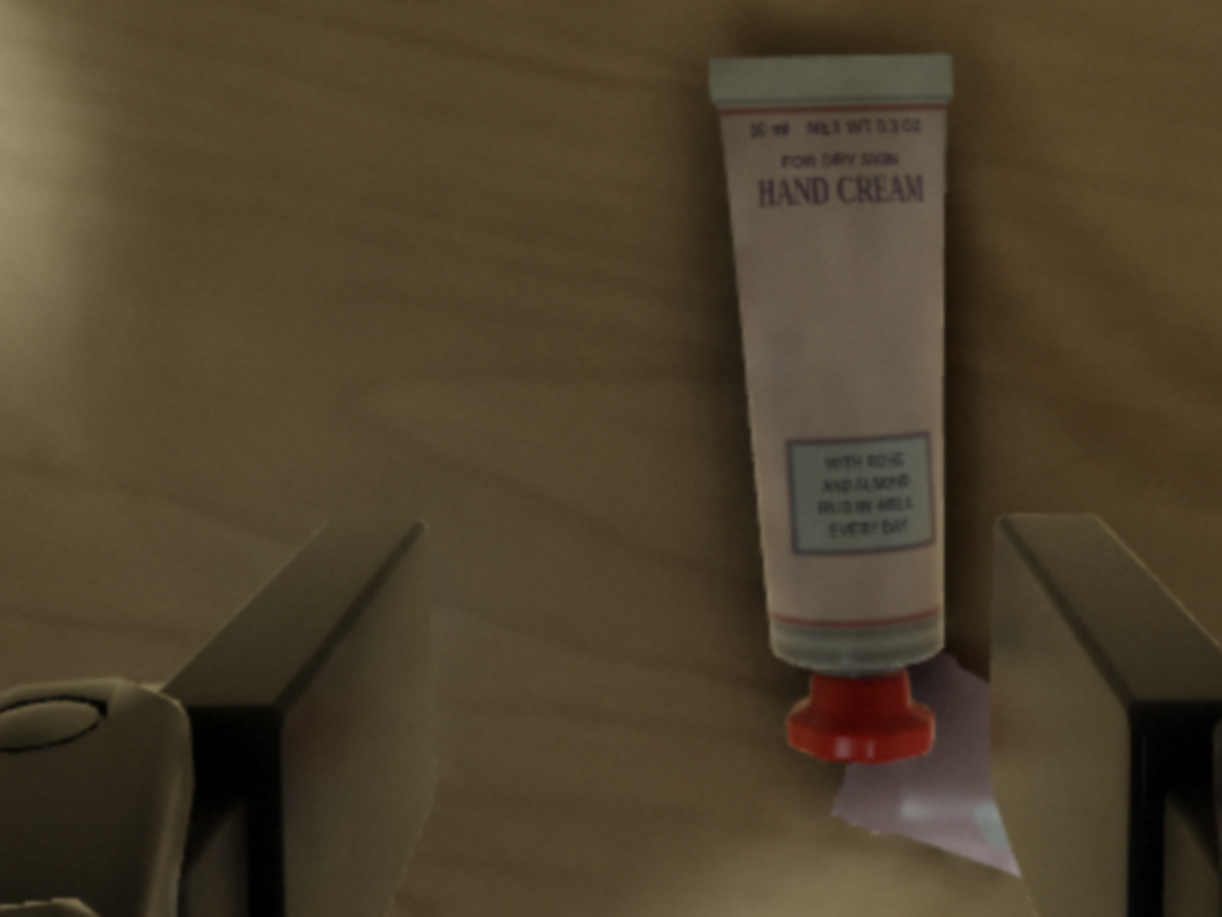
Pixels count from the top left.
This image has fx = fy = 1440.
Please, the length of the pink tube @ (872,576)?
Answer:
roughly 7.1 cm
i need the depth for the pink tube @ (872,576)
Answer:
roughly 15.9 cm
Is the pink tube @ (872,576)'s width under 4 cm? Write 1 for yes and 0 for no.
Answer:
1
